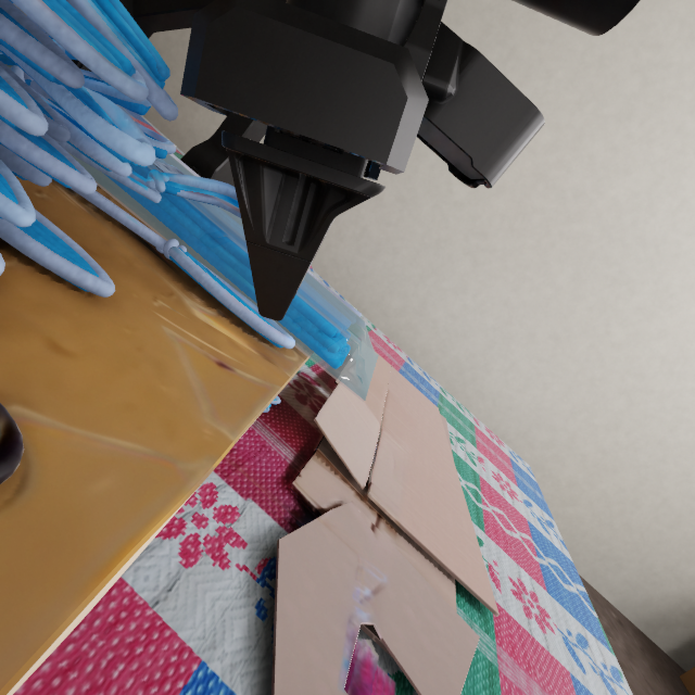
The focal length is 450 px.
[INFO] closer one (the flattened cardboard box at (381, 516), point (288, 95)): point (288, 95)
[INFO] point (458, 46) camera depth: 0.17 m
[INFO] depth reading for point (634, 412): 1.73 m
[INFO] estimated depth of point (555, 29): 1.54 m
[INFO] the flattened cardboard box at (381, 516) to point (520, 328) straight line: 1.26 m
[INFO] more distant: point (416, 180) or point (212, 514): point (416, 180)
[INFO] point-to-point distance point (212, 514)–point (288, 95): 0.46 m
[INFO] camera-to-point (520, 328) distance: 1.75 m
